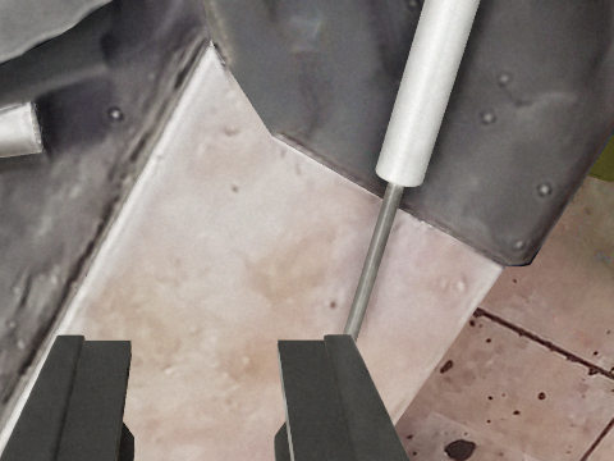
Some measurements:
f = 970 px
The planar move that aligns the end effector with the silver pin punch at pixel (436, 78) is 2.2 in to the right and 1.3 in up.
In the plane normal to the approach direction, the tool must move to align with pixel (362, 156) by 1.6 in to the right and 0.3 in up.
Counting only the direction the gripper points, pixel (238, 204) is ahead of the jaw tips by 4.0 in.
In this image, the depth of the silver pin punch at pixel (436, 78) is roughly 9.0 in.
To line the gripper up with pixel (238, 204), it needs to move 0.4 in to the right.
